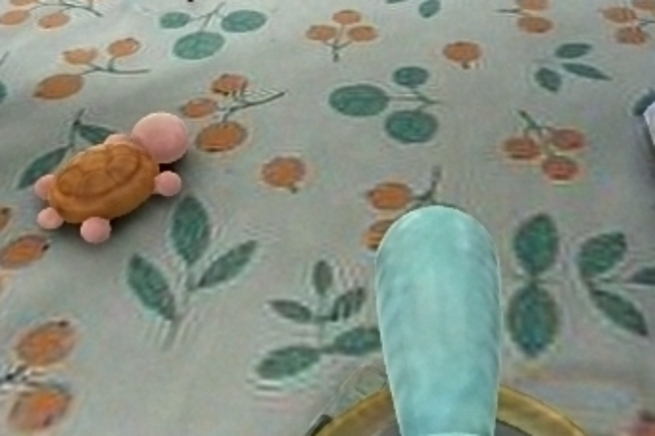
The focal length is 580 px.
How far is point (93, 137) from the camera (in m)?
0.34
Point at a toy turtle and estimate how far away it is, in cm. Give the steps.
Location: (114, 177)
Edge pixels: (44, 227), (187, 134)
Span in pixels = √((187 − 44)² + (227 − 134)²) = 171 px
True span ≈ 8.3 cm
Depth = focal length × true span / span in pixels = 580 × 8.3 / 171 = 28.2 cm
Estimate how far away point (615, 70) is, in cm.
37.4
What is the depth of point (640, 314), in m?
0.26
